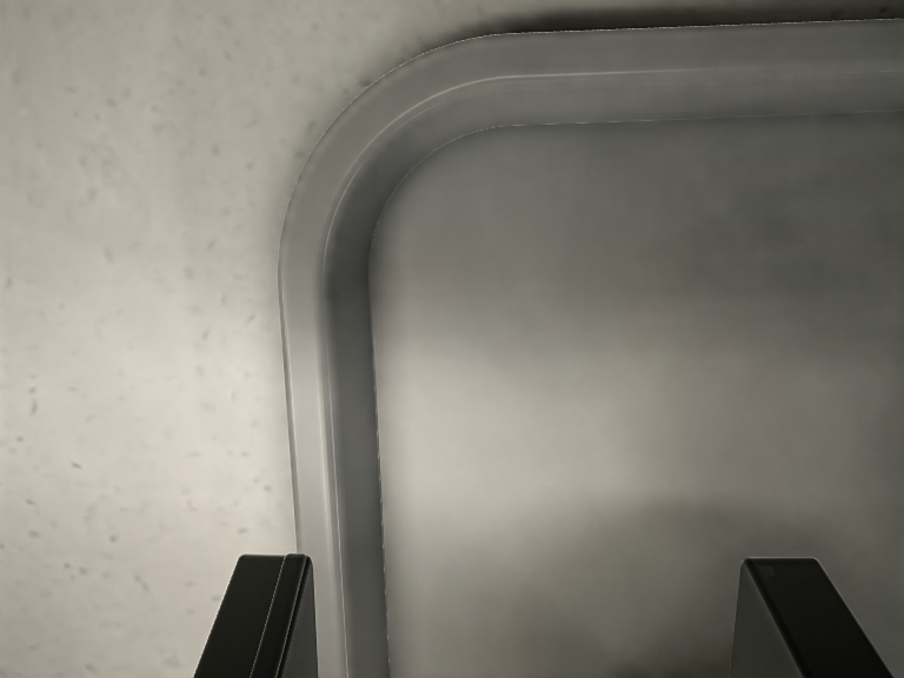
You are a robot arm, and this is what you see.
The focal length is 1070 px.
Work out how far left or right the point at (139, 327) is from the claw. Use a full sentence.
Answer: Compared with the fingertips, the point at (139, 327) sits off to the side by 8.7 centimeters to the left.
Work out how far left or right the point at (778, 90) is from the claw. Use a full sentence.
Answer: Compared with the fingertips, the point at (778, 90) sits off to the side by 6.7 centimeters to the right.
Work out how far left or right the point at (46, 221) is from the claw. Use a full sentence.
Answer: Compared with the fingertips, the point at (46, 221) sits off to the side by 10.9 centimeters to the left.
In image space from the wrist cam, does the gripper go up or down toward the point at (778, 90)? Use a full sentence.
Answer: In the wrist camera image, pointing straight at the point at (778, 90) requires the gripper to move up.
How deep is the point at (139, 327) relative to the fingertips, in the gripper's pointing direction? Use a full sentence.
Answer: To be level with the point at (139, 327), the gripper must still advance 16.5 centimeters.
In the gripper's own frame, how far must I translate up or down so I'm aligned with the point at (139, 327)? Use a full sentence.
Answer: In the gripper frame, the vertical correction needed to align with the point at (139, 327) is 1.8 centimeters down.
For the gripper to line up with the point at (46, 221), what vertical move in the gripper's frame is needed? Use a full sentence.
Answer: In the eye-in-hand camera, the up/down gap between the gripper's aim and the point at (46, 221) is 0.9 centimeters up.
